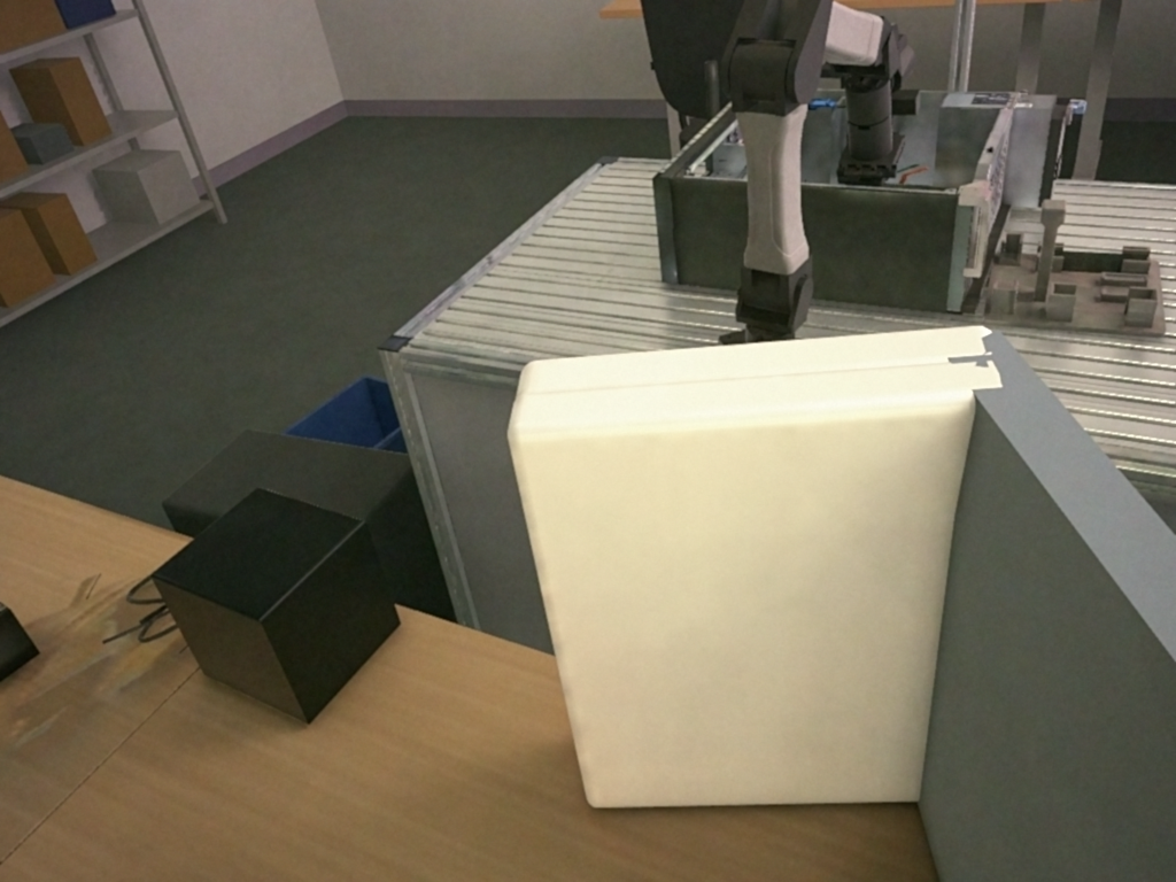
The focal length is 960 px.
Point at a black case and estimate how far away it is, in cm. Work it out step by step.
Position in the image: (267, 566)
Edge pixels: (218, 518), (351, 679)
Span in pixels = √((351 − 218)² + (679 − 518)²) = 209 px
Actual span ≈ 22.0 cm
Depth = focal length × actual span / span in pixels = 960 × 22.0 / 209 = 101.1 cm
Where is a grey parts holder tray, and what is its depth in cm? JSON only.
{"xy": [1013, 300], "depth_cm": 129.1}
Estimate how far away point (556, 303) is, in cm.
151.3
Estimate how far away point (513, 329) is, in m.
1.463
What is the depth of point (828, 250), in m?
1.363
